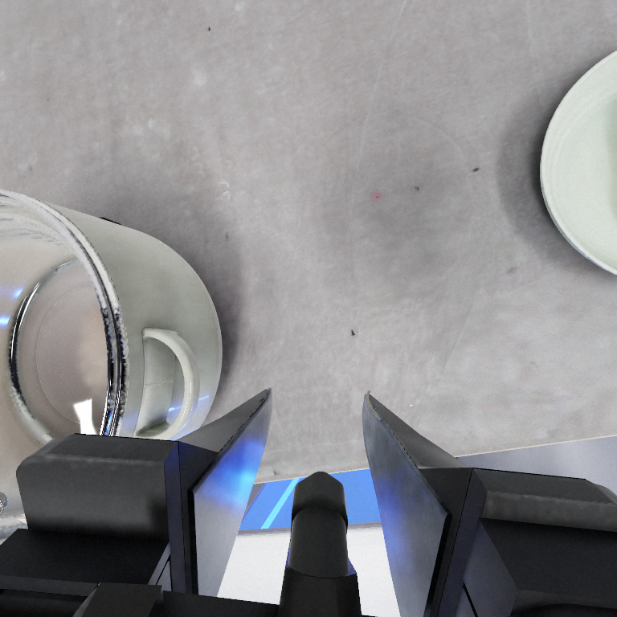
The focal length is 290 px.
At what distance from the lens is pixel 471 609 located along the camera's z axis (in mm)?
50

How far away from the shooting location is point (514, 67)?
25.8 cm

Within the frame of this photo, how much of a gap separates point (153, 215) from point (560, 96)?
40.5cm

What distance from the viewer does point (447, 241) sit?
0.860 feet

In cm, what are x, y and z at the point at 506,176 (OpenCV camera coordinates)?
(17.5, -11.6, 25.5)

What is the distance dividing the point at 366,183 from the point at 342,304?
0.388 ft

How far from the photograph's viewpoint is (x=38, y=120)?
361mm

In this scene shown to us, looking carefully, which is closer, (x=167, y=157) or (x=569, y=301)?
(x=569, y=301)

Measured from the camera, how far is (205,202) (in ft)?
1.021

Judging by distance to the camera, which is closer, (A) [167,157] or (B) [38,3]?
(A) [167,157]

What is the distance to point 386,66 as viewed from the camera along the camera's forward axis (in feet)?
0.919

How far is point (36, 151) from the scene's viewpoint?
359 millimetres

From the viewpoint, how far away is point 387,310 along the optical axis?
0.885 feet

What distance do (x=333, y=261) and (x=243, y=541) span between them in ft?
0.939

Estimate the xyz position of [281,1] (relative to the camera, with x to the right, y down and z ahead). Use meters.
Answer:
(-0.028, -0.323, 0.305)

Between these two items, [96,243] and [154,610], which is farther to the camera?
[96,243]

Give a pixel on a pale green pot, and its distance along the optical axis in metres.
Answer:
(159,347), 0.191 metres

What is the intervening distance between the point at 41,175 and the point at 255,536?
1.574ft
